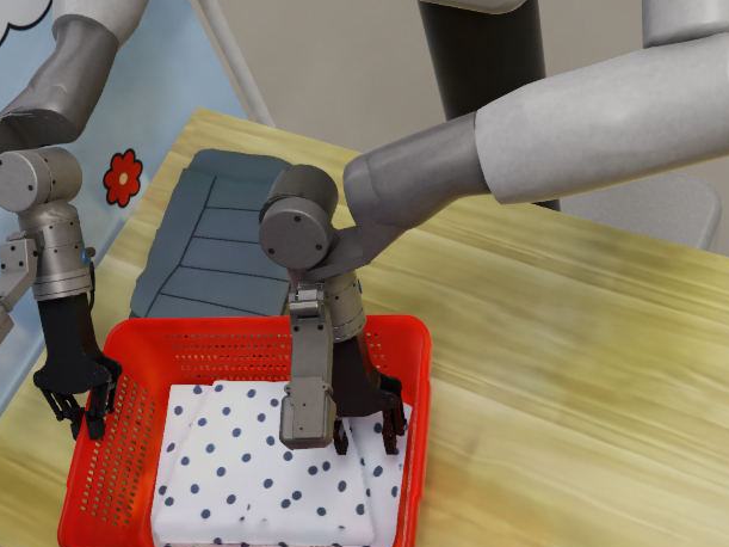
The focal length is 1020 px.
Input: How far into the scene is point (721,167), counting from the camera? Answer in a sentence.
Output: Measured from the camera, point (721,167) is 79 inches away.
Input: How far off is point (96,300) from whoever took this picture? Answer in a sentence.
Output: Point (96,300) sits 48 inches from the camera.
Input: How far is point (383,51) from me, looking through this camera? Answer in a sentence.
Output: From where the picture was taken, point (383,51) is about 93 inches away.
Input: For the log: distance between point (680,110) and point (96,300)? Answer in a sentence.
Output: A string stretched from point (680,110) to point (96,300) would measure 31 inches.
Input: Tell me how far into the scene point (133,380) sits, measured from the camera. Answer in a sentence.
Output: The photo places point (133,380) at a depth of 43 inches.
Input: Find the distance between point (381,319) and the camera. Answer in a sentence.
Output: Seen from the camera, point (381,319) lies at a depth of 39 inches.
